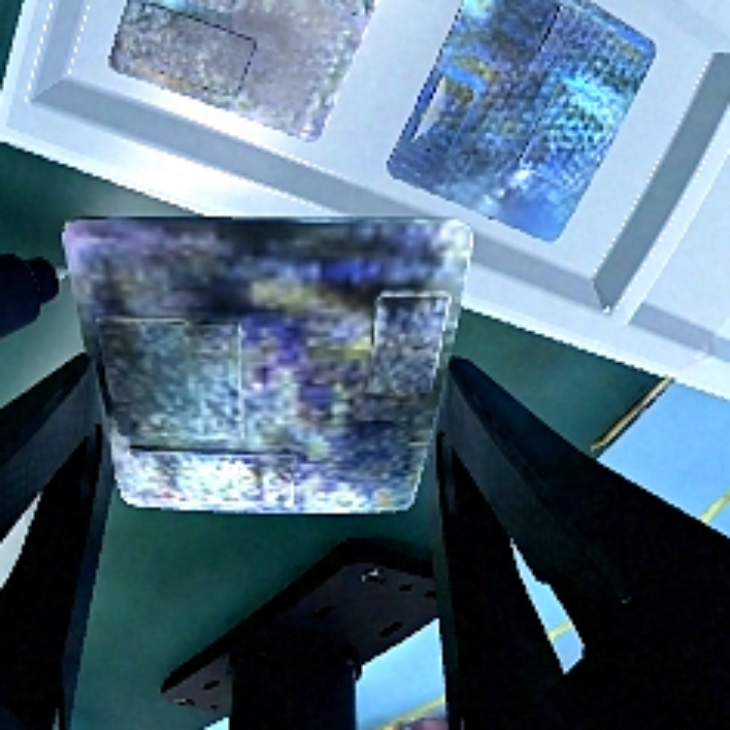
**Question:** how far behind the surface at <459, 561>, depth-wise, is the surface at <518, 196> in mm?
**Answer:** 74 mm

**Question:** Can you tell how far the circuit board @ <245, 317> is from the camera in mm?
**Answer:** 90 mm

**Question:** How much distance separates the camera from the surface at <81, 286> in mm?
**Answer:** 83 mm

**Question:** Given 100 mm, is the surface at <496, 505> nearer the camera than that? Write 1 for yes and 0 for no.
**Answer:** 1

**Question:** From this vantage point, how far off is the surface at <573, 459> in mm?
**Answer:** 71 mm

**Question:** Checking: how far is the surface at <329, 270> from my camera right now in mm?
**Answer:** 86 mm

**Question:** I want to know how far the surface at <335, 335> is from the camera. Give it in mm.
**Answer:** 94 mm

